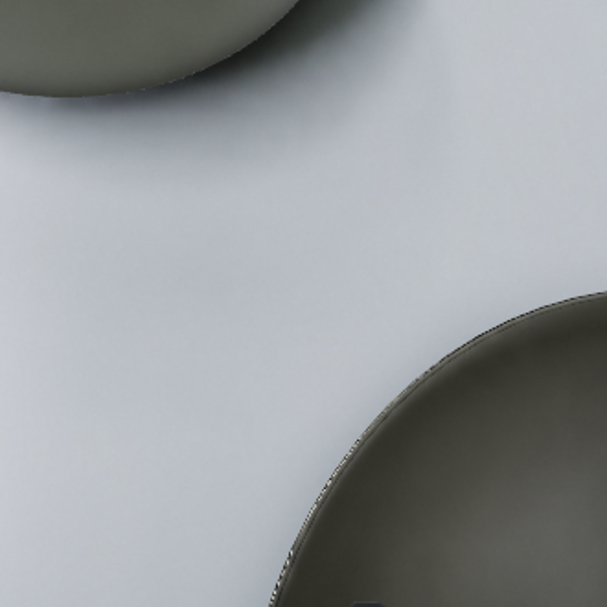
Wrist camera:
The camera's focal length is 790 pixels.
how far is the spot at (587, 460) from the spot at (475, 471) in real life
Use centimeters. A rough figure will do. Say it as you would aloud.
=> two centimetres
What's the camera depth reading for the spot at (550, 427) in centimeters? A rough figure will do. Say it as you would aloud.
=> fifteen centimetres
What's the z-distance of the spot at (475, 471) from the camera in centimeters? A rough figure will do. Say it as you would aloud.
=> fifteen centimetres
